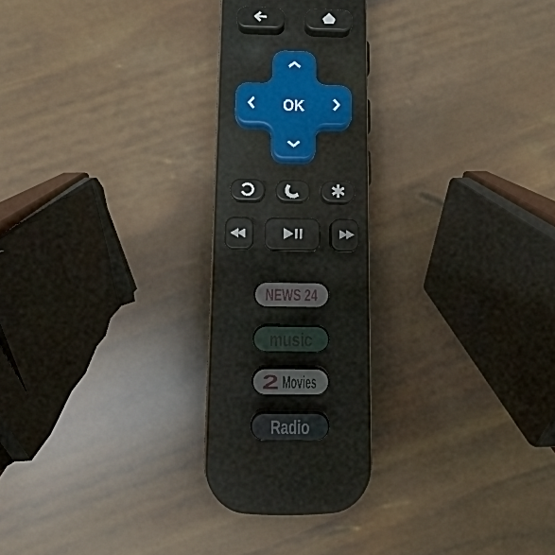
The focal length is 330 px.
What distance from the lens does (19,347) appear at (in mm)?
41

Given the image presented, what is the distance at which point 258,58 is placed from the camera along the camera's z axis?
81mm

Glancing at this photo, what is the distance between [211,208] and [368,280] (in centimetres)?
5.1

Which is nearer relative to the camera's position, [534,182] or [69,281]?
[69,281]

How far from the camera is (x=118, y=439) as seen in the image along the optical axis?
0.325 feet

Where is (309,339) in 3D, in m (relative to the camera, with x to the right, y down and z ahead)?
(0.007, 0.013, 0.079)

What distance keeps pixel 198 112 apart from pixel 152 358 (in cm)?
7.5

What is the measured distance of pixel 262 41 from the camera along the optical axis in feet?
0.265

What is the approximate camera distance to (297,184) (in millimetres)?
79

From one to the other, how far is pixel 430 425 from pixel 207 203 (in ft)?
0.301

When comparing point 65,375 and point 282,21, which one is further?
point 282,21

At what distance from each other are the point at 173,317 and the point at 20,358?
0.058 meters

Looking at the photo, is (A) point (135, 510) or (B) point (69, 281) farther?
(A) point (135, 510)

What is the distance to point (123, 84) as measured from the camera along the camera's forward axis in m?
0.099

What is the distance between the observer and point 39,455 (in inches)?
3.90

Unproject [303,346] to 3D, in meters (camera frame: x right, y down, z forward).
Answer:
(0.006, 0.015, 0.079)

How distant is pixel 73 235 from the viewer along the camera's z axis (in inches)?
2.02
